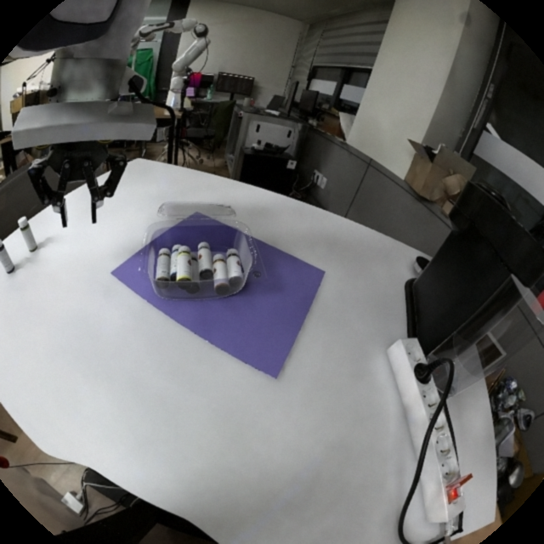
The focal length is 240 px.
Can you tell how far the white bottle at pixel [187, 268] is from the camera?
The white bottle at pixel [187, 268] sits 33.8 cm from the camera.
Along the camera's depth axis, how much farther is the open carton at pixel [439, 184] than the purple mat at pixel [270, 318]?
Measured from the camera, the open carton at pixel [439, 184] sits behind the purple mat at pixel [270, 318] by 68.4 cm.
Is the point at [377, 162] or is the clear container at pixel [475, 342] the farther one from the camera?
Seen from the camera, of the point at [377, 162] and the clear container at pixel [475, 342] the further one is the point at [377, 162].
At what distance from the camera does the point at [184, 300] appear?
In this image, the depth of the point at [184, 300] is roughly 34.9 cm.
